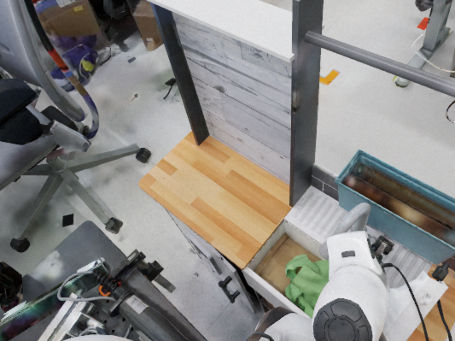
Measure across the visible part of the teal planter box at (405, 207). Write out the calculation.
Actual size ≈ 13.9 cm
Opposite edges: (390, 237), (420, 180)
Size in pixels = sqrt((420 - 390)^2 + (237 - 180)^2) = 64 px
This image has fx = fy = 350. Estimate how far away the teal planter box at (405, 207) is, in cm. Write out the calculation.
Distance from the camera = focal length * actual size / size in pixels = 350 * 13.9 / 64 = 76.0 cm
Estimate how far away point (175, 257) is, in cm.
148.5
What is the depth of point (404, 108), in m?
1.75
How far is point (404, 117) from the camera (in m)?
1.72
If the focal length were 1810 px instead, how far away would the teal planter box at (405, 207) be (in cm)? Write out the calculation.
Distance from the camera = focal length * actual size / size in pixels = 1810 * 13.9 / 64 = 393.1 cm
